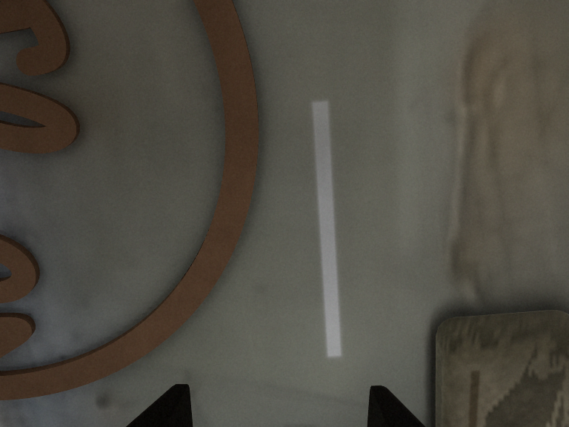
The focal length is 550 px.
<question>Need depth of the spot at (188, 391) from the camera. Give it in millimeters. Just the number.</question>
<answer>109</answer>
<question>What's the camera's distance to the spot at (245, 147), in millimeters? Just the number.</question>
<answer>160</answer>
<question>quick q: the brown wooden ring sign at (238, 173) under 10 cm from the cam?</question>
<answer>no</answer>
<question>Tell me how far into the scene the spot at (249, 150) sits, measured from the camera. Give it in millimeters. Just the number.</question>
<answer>160</answer>
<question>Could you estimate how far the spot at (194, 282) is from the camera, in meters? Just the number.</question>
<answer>0.173</answer>
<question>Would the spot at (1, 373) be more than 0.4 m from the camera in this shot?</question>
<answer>no</answer>
